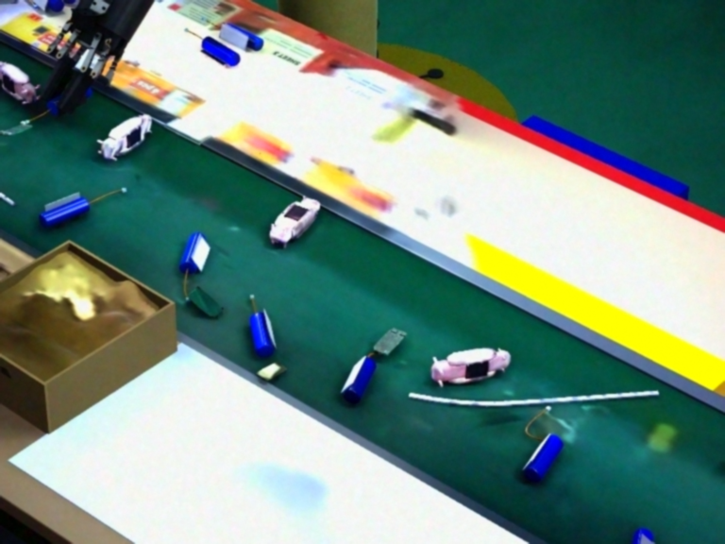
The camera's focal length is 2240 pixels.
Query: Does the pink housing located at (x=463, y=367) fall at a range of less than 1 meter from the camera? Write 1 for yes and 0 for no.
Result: 0
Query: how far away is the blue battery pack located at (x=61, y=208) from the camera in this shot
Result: 2.84 meters.
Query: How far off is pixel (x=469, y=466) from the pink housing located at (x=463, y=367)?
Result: 0.14 meters.
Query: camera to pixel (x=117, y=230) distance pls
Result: 2.84 meters.
